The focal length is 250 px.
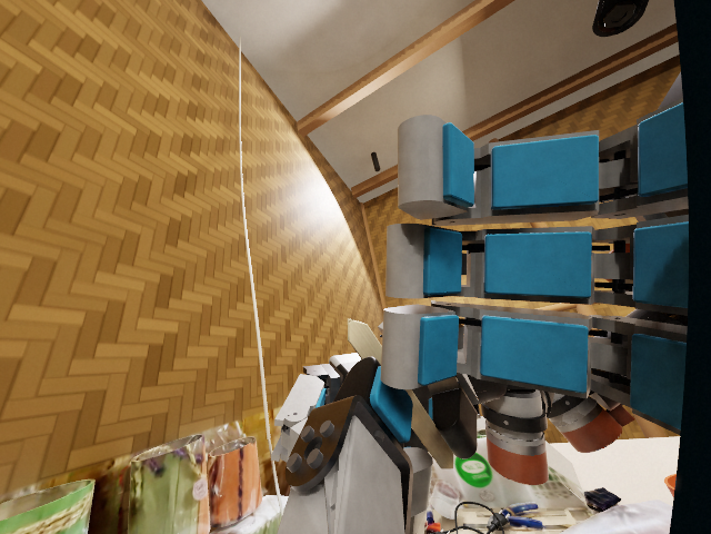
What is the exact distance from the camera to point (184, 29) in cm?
83.4

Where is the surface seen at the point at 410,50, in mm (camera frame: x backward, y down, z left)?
(-1214, -1057, -269)

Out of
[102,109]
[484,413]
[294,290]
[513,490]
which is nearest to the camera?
[484,413]

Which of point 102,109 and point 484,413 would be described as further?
point 102,109

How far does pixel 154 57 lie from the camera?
0.683m

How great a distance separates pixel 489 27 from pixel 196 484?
193.4 cm

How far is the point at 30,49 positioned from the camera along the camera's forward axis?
44.0 centimetres

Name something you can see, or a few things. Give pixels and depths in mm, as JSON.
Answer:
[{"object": "orange pot", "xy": [244, 493], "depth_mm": 414}, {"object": "blue handled pliers", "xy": [534, 524], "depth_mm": 537}]

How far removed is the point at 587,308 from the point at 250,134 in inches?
73.03

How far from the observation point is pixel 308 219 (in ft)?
3.982

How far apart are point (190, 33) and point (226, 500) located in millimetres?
1310

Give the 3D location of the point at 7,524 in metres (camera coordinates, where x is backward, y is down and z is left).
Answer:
(-0.209, 0.217, 0.294)

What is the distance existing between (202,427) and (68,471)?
0.189 m

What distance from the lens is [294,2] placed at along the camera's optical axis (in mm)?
1028

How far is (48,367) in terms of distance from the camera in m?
0.346

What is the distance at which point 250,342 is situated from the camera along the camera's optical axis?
2.199 ft

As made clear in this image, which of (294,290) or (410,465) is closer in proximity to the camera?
(410,465)

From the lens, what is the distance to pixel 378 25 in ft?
3.734
